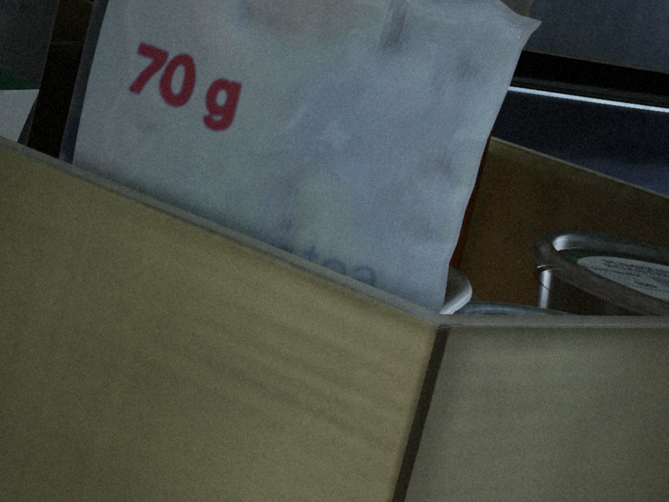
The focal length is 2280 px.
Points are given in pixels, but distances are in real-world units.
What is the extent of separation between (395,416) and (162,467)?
67 mm

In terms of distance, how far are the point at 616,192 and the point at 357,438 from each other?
1.158 feet

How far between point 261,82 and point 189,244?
4.2cm

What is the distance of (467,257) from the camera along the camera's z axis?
849 mm

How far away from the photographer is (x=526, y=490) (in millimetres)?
506

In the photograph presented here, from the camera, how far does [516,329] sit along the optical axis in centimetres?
48.4

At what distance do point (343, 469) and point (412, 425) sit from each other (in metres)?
0.020

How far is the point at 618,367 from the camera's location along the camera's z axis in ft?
1.707

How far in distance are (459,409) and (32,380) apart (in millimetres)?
114

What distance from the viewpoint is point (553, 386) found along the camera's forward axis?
0.502 m

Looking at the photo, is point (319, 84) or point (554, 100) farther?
point (554, 100)

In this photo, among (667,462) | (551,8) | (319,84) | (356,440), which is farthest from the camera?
(551,8)

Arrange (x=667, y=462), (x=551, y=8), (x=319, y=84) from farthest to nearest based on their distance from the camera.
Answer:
(x=551, y=8), (x=667, y=462), (x=319, y=84)

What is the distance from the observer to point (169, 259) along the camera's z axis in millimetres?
509

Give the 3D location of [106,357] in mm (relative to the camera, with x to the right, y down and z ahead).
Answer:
(-52, 24, 521)

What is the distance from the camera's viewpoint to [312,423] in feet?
1.581

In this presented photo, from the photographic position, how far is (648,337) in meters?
0.526

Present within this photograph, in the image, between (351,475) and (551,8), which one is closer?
(351,475)

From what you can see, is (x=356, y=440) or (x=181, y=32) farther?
(x=181, y=32)

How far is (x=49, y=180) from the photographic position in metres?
0.534

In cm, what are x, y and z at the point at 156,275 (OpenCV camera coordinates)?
(-4.0, 0.5, 51.2)

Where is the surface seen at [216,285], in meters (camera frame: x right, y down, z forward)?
(-0.026, 0.008, 0.500)
